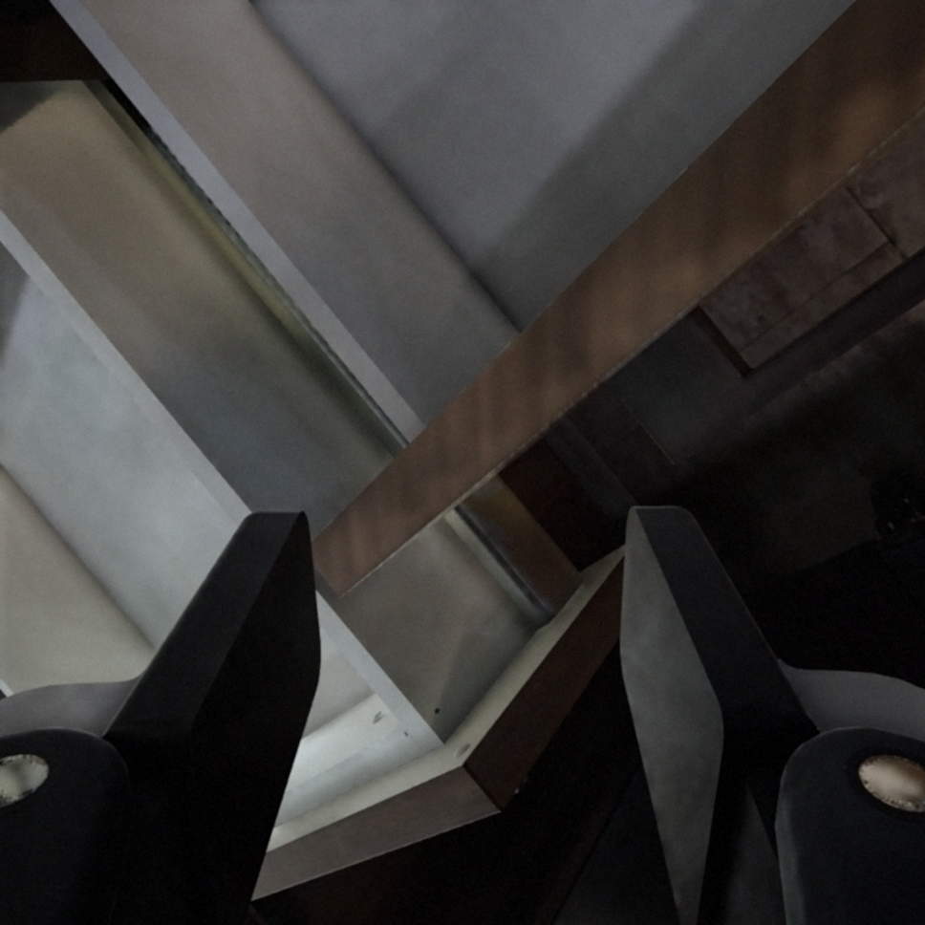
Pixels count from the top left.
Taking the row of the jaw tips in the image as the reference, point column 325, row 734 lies below it.
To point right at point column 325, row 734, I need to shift 8.9 cm to the left and 24.9 cm down.
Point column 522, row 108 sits 22.9 cm from the gripper's fingertips.
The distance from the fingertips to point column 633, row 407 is 16.2 cm.
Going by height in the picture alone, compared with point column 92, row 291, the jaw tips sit lower.
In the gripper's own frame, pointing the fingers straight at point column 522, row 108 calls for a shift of 1.3 cm to the right and 6.2 cm up.
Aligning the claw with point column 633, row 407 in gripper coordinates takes 4.6 cm to the right and 2.4 cm down.
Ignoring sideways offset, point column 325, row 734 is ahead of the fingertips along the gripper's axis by 27.5 cm.
